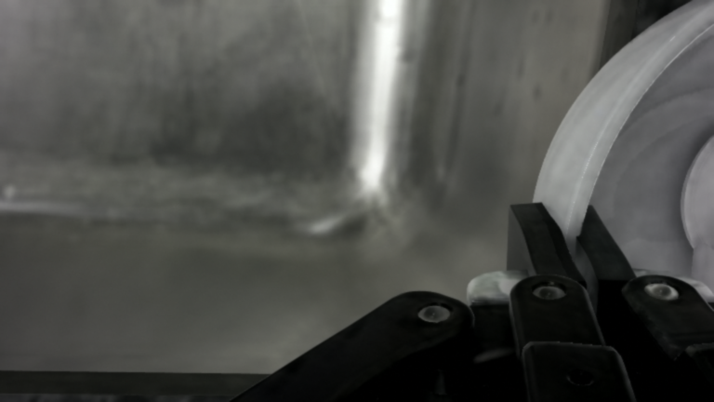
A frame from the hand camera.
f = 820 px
**Question:** Which of these is closer to the viewer: the spot at pixel 58,207 or the spot at pixel 297,376?
**Answer:** The spot at pixel 297,376 is closer to the camera.

**Question:** Is the spot at pixel 303,11 further back in the scene than the spot at pixel 579,393? (yes/no)
**Answer:** Yes

**Question:** How far is the spot at pixel 303,7 from where the picture was taken?
**Answer:** Roughly 12.9 inches from the viewpoint.

**Question:** Looking at this photo, what's the depth of the spot at pixel 139,187?
**Answer:** The depth is 12.8 inches.

**Question:** From where this photo was taken, how far away is the spot at pixel 168,146?
**Answer:** Close to 12.9 inches.

**Question:** How far is the spot at pixel 139,187 from the spot at pixel 297,376?
**Answer:** ~9.2 inches

**Question:** Say how far the spot at pixel 579,393 is from the spot at pixel 58,207.
**Answer:** The distance is about 10.2 inches.

